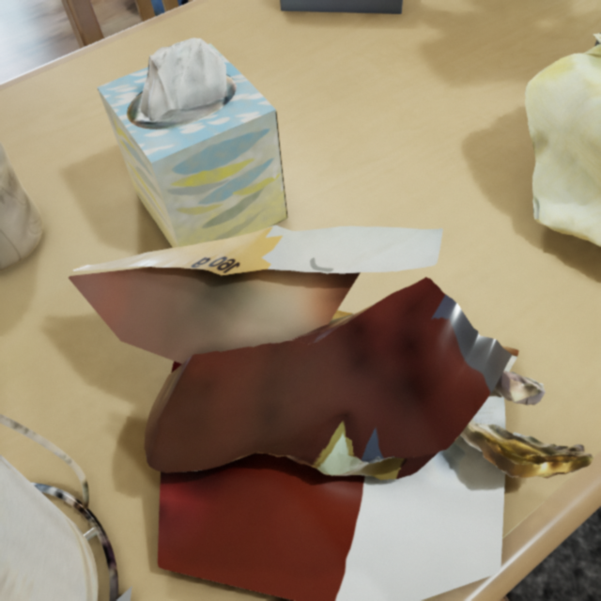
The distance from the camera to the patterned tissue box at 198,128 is 50.9 cm.
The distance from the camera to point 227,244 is 44.5 cm.
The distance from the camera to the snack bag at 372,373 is 38.7 cm.
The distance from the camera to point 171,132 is 50.7 cm.
